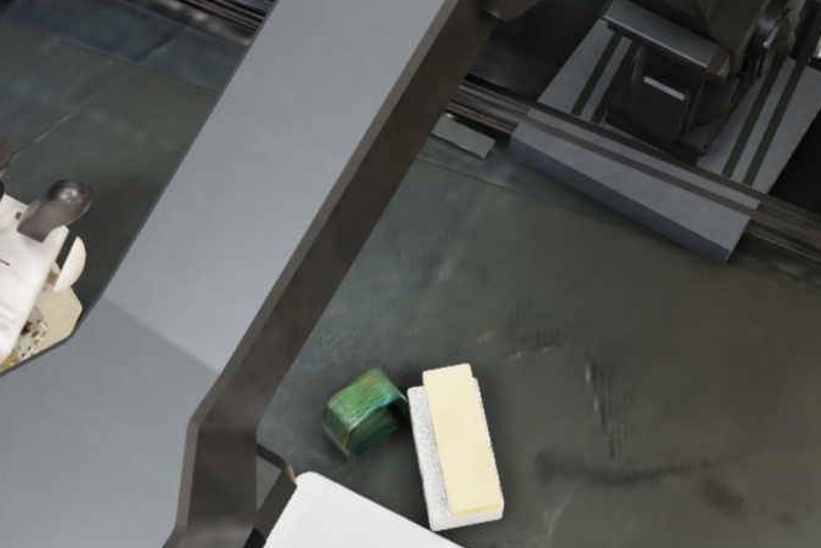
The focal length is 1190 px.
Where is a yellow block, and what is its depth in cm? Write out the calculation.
Position in the image: (452, 405)
Opposite edges: (447, 367), (477, 513)
Span in pixels = sqrt((477 - 447)**2 + (513 - 367)**2) = 149 px
Physical span ~ 7.7 cm
Depth = focal length * physical span / span in pixels = 1190 * 7.7 / 149 = 61.5 cm
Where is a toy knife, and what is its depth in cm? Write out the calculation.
Position in the image: (69, 200)
Opposite edges: (41, 194), (66, 225)
Span in pixels = sqrt((66 - 41)**2 + (225 - 194)**2) = 40 px
Physical span ~ 1.7 cm
Depth = focal length * physical span / span in pixels = 1190 * 1.7 / 40 = 50.6 cm
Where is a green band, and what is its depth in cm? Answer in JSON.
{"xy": [361, 410], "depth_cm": 58.8}
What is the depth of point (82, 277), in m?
0.673
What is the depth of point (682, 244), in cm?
67.5
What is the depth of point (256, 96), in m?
0.270
